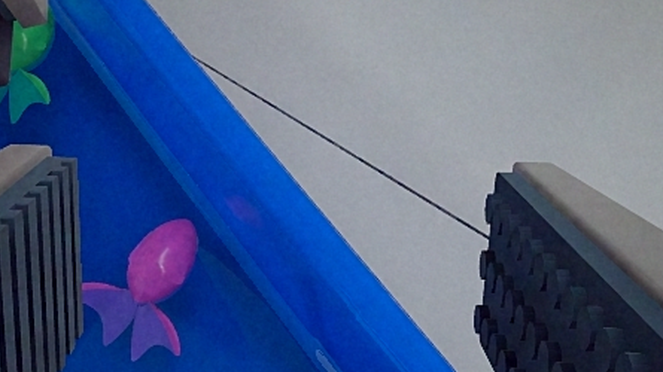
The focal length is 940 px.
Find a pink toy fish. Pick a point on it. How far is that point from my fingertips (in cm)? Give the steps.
Where the fingertips would meet: at (280, 248), depth: about 10.1 cm
Pink toy fish: at (175, 256), depth: about 24.8 cm
Forward = object depth - fingertip depth = 24.8 - 10.1 = 14.7 cm
Right of the fingertips: about -3.1 cm
Down from the fingertips: about -0.1 cm
Distance = sqrt(forward^2 + right^2 + down^2) = sqrt(14.7^2 + (-3.1)^2 + (-0.1)^2) = 15.0 cm
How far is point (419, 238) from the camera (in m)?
0.28
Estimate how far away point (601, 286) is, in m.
0.07
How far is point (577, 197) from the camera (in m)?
0.08
